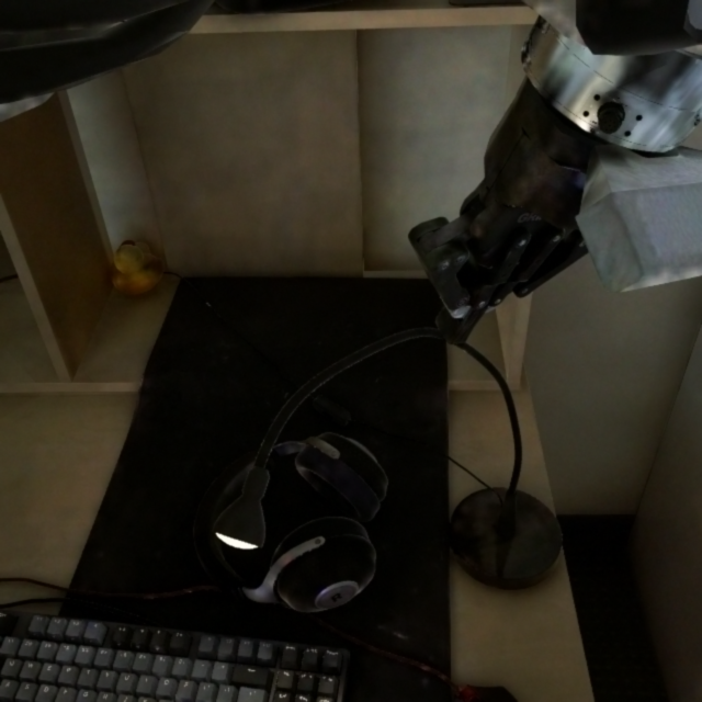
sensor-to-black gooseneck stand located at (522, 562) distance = 32.3in
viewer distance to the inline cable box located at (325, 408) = 38.9in
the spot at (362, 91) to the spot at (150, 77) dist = 10.9in
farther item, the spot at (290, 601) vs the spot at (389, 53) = the spot at (389, 53)
